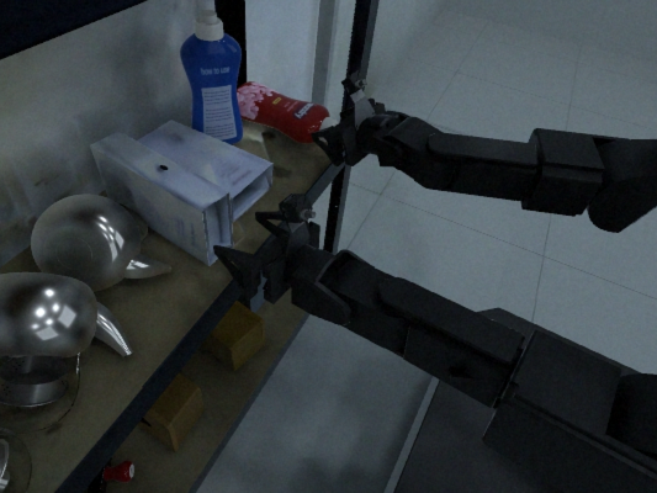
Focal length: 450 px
* **farther target (the silver teapot at <86, 232>, the red softener bottle at <289, 111>):** The red softener bottle.
* **the blue softener bottle at <206, 78> camera depth:** 73.8 centimetres.
* **viewer distance to the surface at <270, 22>:** 112.2 centimetres.
* **the surface at <252, 173> distance to camera:** 72.1 centimetres.
* **line length the surface at <36, 125> to the surface at <252, 173>:** 31.5 centimetres.
* **less depth (the surface at <494, 224> vs the surface at <264, 382>):** The surface at <264, 382>.
* **the surface at <567, 415> range from camera:** 37.7 centimetres.
* **the surface at <446, 153> depth:** 62.7 centimetres.
